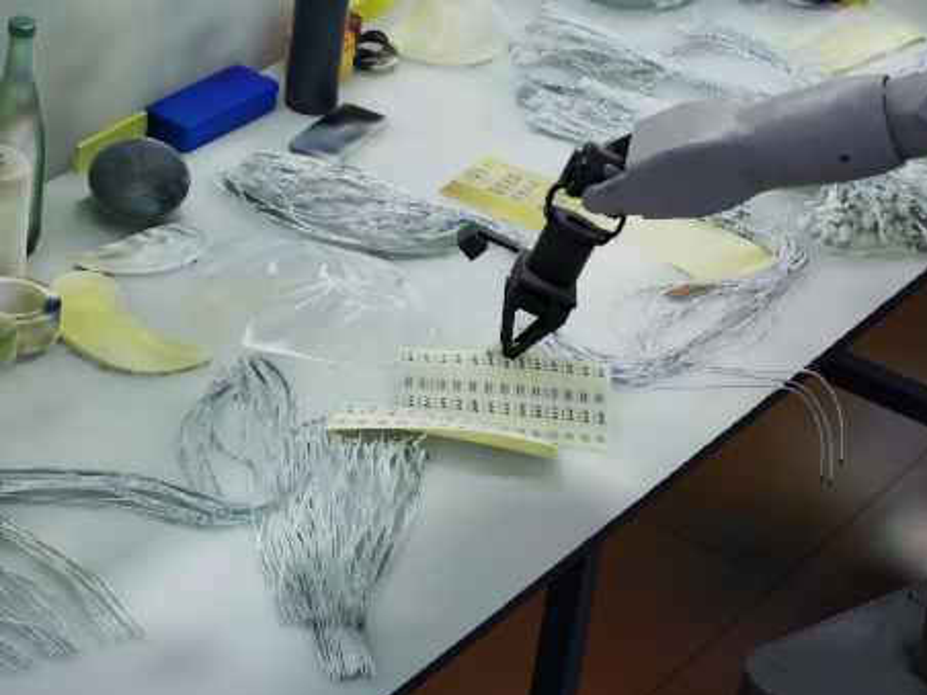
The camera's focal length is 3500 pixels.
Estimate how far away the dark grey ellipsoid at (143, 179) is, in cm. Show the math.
Actual size ≈ 11.3 cm
Endpoints: (88, 179), (190, 179)
Size in the image = 190 − 88 = 102 px
Depth = focal length × actual size ÷ size in the image = 3500 × 11.3 ÷ 102 = 387.7 cm
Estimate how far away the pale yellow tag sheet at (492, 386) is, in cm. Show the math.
Actual size ≈ 22.7 cm
Endpoints: (399, 368), (610, 409)
Size in the image = √((610 − 399)² + (409 − 368)²) = 215 px
Depth = focal length × actual size ÷ size in the image = 3500 × 22.7 ÷ 215 = 369.5 cm
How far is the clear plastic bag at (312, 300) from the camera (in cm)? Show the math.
Actual size ≈ 27.5 cm
Endpoints: (186, 285), (436, 316)
Size in the image = √((436 − 186)² + (316 − 285)²) = 252 px
Depth = focal length × actual size ÷ size in the image = 3500 × 27.5 ÷ 252 = 381.9 cm
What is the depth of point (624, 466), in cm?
364.0
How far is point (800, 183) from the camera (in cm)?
355.9
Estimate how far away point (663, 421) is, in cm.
372.7
